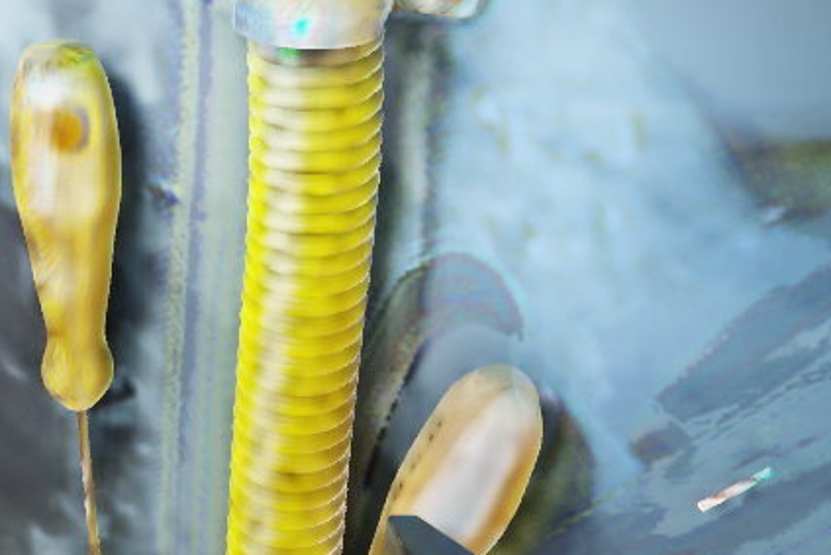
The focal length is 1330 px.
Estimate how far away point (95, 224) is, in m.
0.27
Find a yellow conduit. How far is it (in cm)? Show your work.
Pixel: (281, 534)
Opposite edges: (241, 315), (364, 320)
Span in pixels = √((364 − 241)² + (320 − 315)²) = 123 px
Actual span ≈ 2.4 cm
Depth = focal length × actual span ÷ span in pixels = 1330 × 2.4 ÷ 123 = 26.0 cm
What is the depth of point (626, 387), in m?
0.27
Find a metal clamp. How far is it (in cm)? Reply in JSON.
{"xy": [279, 22], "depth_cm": 22.3}
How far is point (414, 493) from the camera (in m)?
0.27
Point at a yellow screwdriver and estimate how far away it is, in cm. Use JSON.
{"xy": [75, 201], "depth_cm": 26.0}
